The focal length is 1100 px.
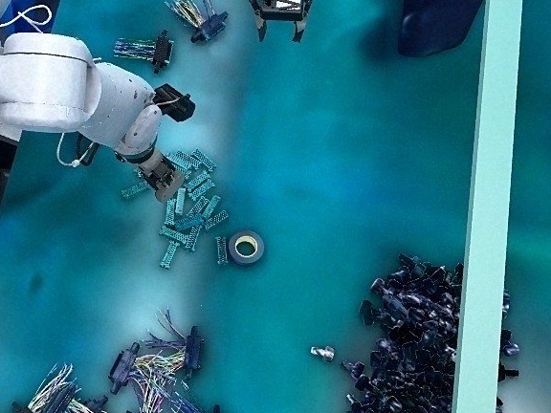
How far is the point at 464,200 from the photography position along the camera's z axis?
6.700 ft

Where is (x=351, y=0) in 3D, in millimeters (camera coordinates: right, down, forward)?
(152, -413, 2202)

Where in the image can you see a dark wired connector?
(60, 399)

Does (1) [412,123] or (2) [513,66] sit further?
(1) [412,123]

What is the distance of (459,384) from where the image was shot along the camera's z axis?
3.579 ft

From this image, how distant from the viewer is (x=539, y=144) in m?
2.111

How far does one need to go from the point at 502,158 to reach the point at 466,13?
1.052 m

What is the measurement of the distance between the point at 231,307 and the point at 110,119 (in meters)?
0.573

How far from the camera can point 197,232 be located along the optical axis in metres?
1.942

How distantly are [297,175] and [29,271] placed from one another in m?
0.517

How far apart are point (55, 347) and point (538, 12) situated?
1.173 m

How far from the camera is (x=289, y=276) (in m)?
1.937

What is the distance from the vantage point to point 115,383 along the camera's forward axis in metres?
1.795

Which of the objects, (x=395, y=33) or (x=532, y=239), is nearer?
(x=532, y=239)

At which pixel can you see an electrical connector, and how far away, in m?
(206, 32), 2.101 m

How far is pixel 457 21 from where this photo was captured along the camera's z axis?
2.179m

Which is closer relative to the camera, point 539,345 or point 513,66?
point 513,66

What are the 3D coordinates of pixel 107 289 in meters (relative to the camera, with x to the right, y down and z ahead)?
(-0.291, 0.144, 1.887)

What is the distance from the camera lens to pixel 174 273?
1.914 meters
